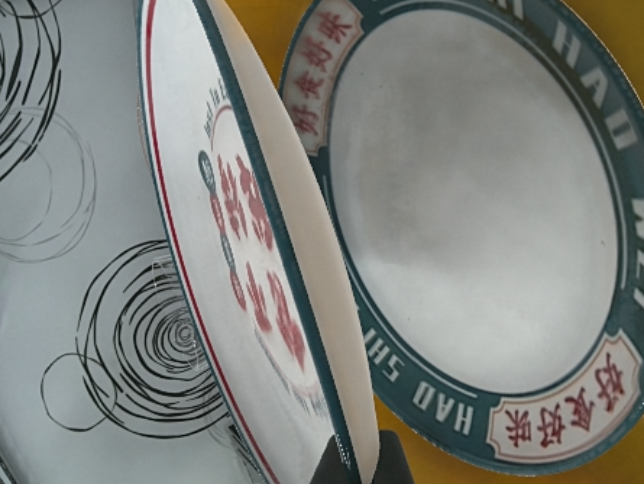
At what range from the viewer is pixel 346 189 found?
0.237m

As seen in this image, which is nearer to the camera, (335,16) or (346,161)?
(335,16)

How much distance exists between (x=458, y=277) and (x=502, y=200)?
0.140ft

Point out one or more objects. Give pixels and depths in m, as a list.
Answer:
- white plate [230, 186]: 0.170 m

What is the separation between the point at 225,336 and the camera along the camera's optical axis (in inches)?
9.17

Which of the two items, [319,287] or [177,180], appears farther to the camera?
[177,180]

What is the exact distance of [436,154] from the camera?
178mm

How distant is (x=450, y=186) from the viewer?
0.178 metres

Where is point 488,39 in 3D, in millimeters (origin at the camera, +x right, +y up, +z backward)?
(48, 61, -136)

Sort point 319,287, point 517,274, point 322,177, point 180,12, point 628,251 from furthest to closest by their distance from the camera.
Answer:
point 322,177, point 517,274, point 180,12, point 628,251, point 319,287

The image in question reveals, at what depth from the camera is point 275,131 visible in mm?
72

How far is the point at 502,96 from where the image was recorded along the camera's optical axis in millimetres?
144

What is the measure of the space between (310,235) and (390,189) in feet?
0.470

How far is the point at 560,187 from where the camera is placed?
0.136 m

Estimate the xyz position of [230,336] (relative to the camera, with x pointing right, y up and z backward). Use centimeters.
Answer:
(-4.3, -4.3, -22.9)

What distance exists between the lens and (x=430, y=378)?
21.7 centimetres

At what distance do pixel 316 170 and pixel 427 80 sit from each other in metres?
0.086

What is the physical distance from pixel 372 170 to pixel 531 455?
13.3 centimetres
